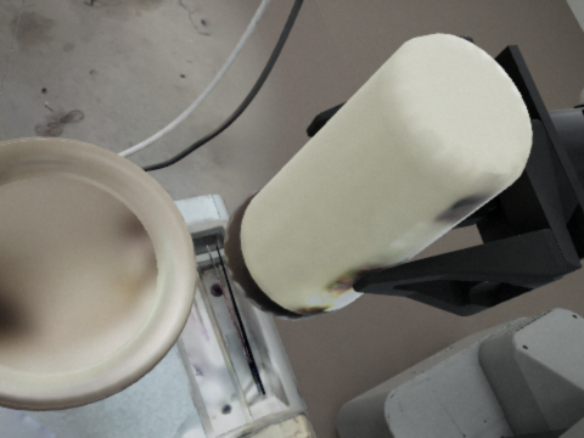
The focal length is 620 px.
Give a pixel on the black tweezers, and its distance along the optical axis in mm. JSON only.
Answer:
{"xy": [258, 381], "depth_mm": 539}

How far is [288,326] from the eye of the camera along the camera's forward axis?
55.75 inches

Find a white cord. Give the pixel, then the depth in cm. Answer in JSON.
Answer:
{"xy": [206, 90], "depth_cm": 50.3}

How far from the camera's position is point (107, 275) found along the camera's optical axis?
30.0 centimetres

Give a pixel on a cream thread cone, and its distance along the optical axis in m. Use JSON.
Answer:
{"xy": [363, 209], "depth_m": 0.215}

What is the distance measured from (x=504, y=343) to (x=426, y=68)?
116.7cm

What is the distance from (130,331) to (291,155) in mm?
1335

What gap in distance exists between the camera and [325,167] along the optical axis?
0.22 m

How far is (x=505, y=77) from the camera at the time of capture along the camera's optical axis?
0.21 metres

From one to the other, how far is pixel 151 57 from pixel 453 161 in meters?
1.46

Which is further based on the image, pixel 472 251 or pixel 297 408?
pixel 297 408

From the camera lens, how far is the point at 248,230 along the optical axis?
0.28m

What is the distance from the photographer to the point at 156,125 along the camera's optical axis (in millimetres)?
1470

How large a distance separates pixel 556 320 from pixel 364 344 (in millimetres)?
440

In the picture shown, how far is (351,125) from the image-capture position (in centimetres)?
21.0

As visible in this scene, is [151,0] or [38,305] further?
[151,0]

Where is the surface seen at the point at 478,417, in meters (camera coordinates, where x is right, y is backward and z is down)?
(0.382, -1.252, 0.407)

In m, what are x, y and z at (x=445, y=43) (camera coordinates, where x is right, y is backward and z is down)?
(0.052, -0.206, -0.059)

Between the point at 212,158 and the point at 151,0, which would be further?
the point at 151,0

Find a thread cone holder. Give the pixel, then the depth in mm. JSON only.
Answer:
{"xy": [18, 257], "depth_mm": 285}

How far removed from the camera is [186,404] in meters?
0.50
